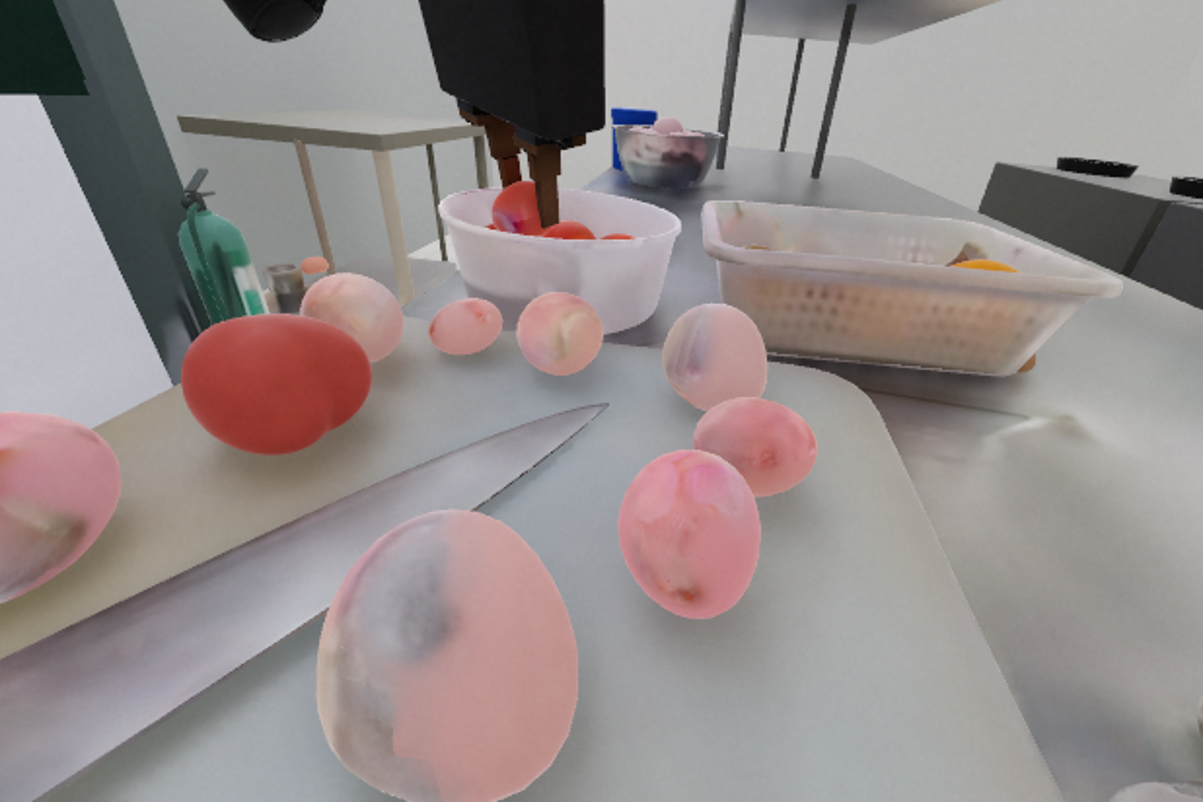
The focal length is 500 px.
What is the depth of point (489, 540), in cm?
11.2
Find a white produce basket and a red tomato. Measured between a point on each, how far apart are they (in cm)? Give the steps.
White produce basket: pixel (847, 271), depth: about 31.2 cm
Red tomato: pixel (298, 396), depth: about 18.0 cm
Gap in the image plane: about 25.6 cm
Depth gap = 31.2 - 18.0 = 13.2 cm
Total distance = sqrt(gap in the image plane^2 + depth gap^2) = sqrt(25.6^2 + 13.2^2) = 28.8 cm
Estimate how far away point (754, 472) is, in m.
0.175
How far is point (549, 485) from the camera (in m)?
0.197
